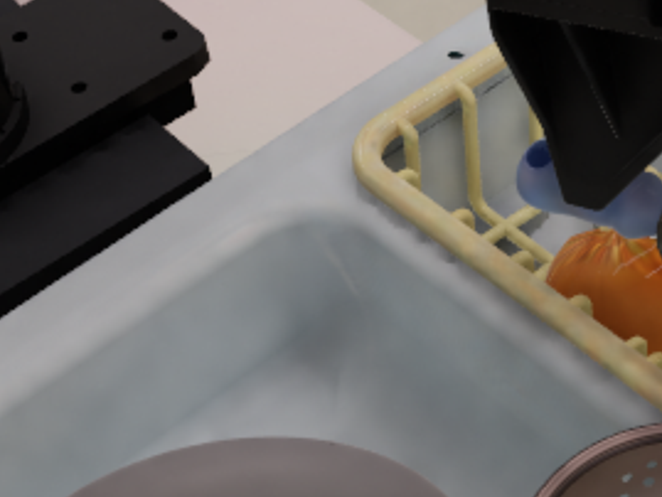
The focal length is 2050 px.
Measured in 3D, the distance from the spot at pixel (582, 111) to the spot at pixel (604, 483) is 9.9 centimeters.
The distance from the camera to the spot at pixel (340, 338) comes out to 67.4 centimeters.
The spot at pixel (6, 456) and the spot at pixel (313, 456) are 28.7 centimeters apart.
